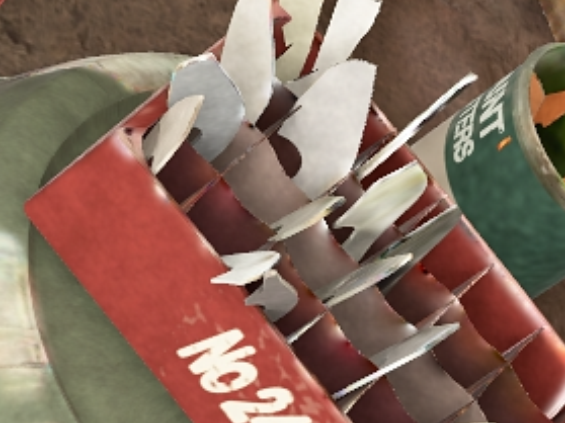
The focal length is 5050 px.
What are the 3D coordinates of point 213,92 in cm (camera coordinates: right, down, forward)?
(-4.6, -8.0, 338.9)

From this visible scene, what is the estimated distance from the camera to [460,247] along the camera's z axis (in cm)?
356.3

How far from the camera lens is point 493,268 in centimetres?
355.7

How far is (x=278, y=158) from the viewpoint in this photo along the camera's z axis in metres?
3.530

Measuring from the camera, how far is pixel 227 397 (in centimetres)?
341.3

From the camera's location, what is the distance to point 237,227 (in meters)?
3.427

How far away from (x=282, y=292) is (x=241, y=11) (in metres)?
0.209

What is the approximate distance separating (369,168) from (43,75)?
9.53 inches

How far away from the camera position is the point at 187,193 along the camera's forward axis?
3432 mm

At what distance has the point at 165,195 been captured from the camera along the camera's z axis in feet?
11.031

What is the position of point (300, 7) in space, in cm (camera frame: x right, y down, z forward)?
(1.3, -14.3, 352.9)

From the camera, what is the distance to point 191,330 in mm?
3402

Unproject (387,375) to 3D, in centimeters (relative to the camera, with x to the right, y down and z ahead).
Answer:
(7.3, 11.3, 349.5)

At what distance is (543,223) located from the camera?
151.05 inches

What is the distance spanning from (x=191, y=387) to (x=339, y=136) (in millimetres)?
212

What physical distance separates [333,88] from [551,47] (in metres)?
0.418
